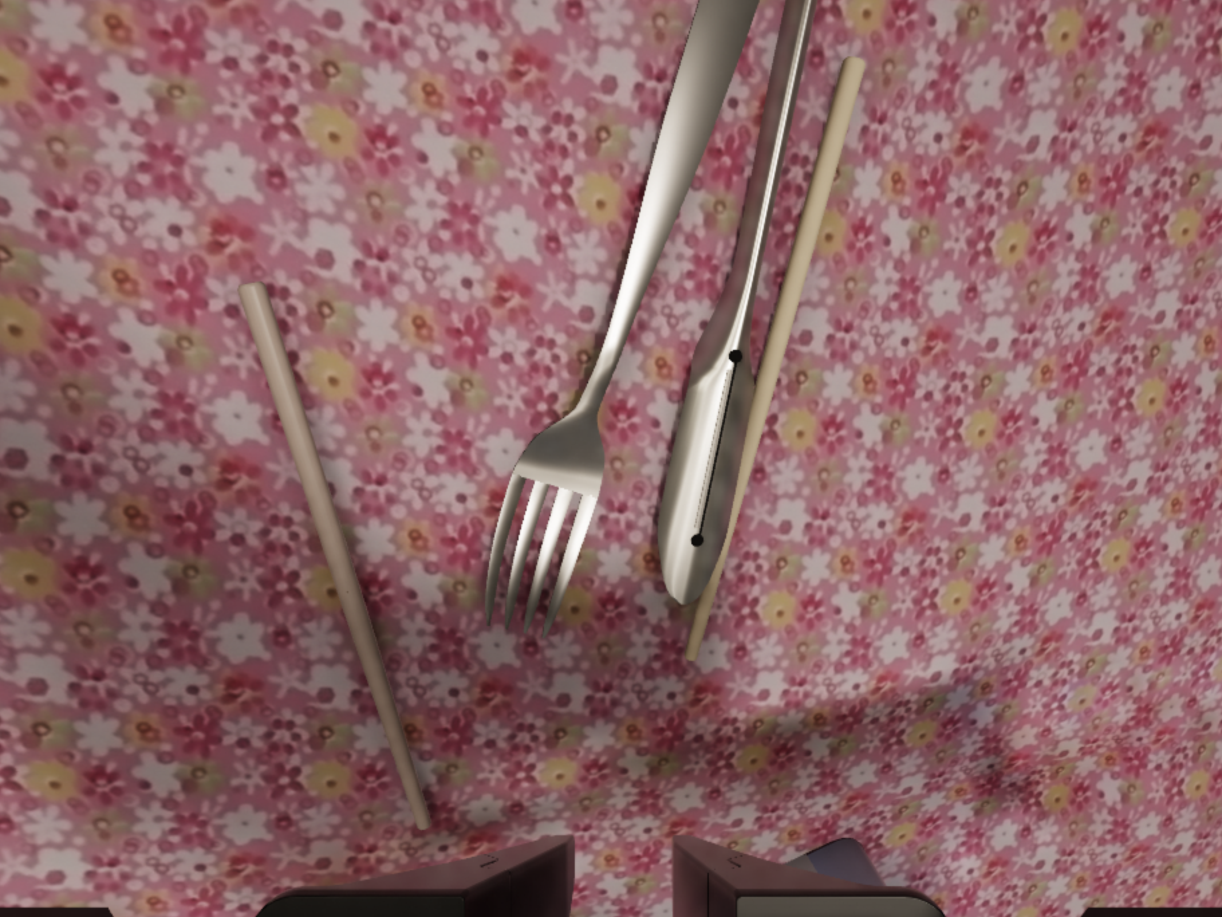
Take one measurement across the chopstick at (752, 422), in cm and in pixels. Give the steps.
Physical size ≈ 18.9 cm
Edges: (686, 659), (855, 57)
Size in the image = √((855 − 686)² + (659 − 57)²) = 625 px
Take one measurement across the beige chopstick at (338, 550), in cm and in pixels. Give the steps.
Physical size ≈ 17.0 cm
Edges: (249, 283), (430, 826)
Size in the image = √((430 − 249)² + (826 − 283)²) = 572 px
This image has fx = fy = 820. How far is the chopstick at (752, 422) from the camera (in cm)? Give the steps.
Depth = focal length × physical size / size in the image = 820 × 18.9 / 625 = 24.8 cm
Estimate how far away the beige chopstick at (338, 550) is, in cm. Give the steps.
Depth = focal length × physical size / size in the image = 820 × 17.0 / 572 = 24.4 cm
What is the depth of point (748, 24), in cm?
22.5
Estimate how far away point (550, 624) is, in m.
0.241
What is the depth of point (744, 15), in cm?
22.4
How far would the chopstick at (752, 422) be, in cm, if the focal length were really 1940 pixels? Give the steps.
Depth = focal length × physical size / size in the image = 1940 × 18.9 / 625 = 58.7 cm
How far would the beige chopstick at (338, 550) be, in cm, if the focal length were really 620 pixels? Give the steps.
Depth = focal length × physical size / size in the image = 620 × 17.0 / 572 = 18.4 cm
